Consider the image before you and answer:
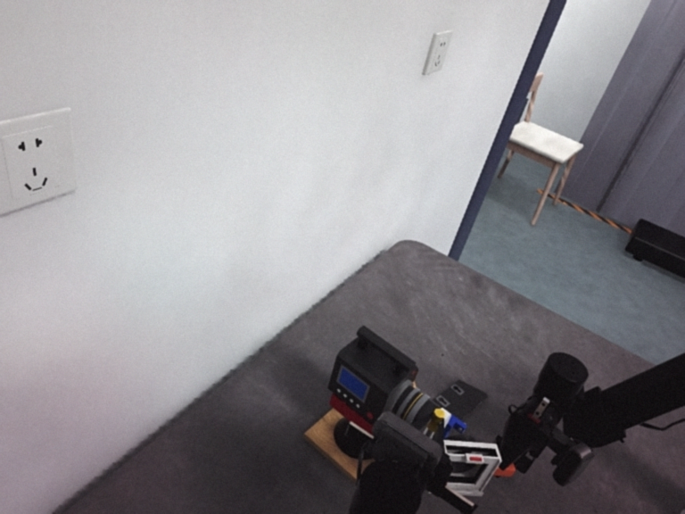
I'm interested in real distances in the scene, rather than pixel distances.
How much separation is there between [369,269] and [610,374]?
0.600 meters

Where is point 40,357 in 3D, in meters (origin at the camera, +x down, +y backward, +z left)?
(0.115, -0.605, 0.346)

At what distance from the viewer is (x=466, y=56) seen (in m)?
1.296

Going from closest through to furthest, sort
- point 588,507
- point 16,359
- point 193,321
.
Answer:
point 16,359, point 193,321, point 588,507

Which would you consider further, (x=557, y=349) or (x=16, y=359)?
(x=557, y=349)

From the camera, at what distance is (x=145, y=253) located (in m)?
0.669

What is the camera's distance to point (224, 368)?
100.7 centimetres

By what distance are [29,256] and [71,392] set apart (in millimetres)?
232

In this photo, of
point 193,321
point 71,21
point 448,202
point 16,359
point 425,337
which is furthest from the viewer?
point 448,202

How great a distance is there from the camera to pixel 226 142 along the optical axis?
697 millimetres

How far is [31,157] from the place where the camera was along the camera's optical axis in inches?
18.46

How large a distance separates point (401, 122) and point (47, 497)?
3.054 ft

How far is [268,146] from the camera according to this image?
2.555ft

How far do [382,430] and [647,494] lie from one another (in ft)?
2.231

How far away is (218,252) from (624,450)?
0.858 meters

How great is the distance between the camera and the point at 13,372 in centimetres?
58.3

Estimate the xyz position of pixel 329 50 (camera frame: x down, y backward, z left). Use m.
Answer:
(-0.310, -0.792, 0.019)

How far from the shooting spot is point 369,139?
1.059 m

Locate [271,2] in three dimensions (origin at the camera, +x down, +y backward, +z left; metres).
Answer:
(-0.309, -0.641, 0.086)

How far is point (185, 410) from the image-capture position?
3.144ft

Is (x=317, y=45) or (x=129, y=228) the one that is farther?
(x=317, y=45)

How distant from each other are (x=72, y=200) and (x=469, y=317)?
37.00 inches

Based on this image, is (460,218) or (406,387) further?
(460,218)
